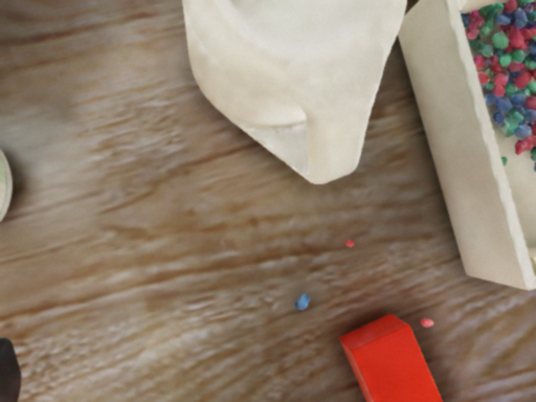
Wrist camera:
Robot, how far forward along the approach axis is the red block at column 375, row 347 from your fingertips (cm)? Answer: 13.0
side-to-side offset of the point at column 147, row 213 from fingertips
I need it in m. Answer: left: 0.062
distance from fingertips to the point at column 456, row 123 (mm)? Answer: 199
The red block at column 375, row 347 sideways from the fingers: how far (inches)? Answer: right: 1.8
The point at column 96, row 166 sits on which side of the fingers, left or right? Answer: left
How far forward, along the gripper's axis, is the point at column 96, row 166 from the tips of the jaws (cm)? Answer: 19.0
